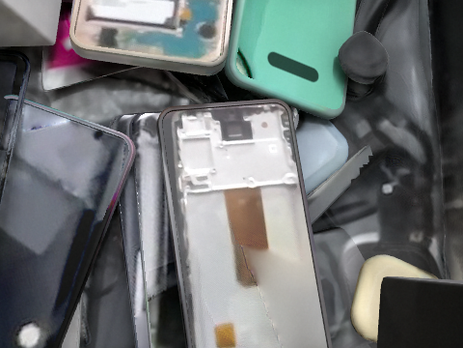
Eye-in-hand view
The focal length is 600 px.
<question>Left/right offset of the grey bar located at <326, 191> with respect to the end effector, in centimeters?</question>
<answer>Right 6.9 centimeters.</answer>
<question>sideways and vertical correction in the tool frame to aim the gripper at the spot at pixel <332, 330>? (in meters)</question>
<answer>Right 0.069 meters, down 0.120 meters.</answer>
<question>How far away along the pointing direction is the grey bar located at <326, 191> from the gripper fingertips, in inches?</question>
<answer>10.3 inches.</answer>
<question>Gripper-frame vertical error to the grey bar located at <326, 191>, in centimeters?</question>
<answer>Down 4.9 centimeters.</answer>
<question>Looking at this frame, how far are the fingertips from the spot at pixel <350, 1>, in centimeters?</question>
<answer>32.0 centimeters.</answer>
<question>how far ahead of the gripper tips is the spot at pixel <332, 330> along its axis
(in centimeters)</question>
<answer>22.4 centimeters.</answer>
